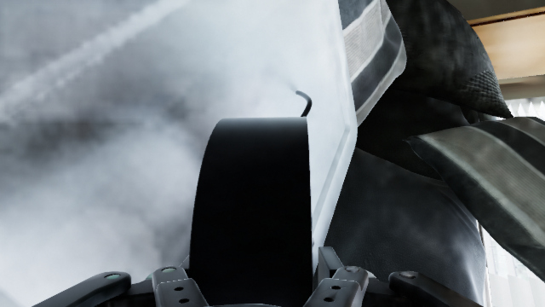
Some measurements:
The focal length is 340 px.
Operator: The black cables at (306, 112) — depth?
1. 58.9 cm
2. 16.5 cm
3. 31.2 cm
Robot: 3
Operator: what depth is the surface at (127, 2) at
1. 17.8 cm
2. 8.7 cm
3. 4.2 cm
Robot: 1
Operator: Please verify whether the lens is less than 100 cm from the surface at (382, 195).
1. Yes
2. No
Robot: 1
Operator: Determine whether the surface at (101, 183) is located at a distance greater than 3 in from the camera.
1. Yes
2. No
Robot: 1
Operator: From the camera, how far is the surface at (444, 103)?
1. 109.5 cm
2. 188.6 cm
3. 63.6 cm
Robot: 1
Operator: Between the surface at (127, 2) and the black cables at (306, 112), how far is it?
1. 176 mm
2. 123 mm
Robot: 1
